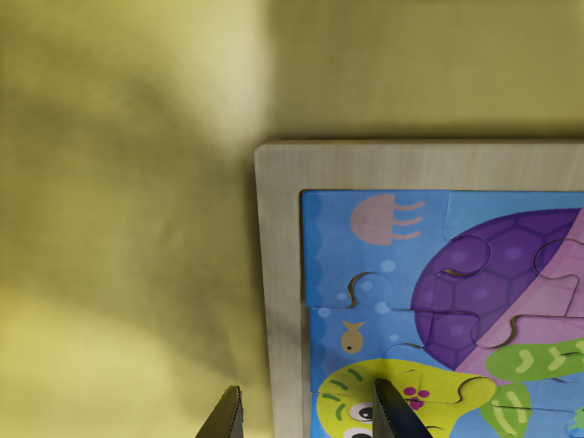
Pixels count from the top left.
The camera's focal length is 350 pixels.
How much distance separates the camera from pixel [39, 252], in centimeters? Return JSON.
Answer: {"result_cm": 9.0}
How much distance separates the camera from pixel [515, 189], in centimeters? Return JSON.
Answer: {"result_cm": 6.7}
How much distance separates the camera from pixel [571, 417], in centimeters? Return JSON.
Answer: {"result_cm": 9.1}
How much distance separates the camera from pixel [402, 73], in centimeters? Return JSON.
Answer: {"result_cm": 6.4}
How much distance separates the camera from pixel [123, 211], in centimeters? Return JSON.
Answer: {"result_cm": 8.3}
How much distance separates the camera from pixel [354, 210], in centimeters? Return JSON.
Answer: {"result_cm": 7.2}
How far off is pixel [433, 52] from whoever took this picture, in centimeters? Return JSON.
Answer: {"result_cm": 6.3}
